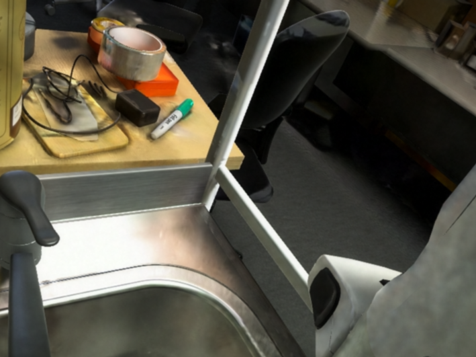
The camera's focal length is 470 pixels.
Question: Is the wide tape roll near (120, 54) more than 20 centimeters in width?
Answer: nope

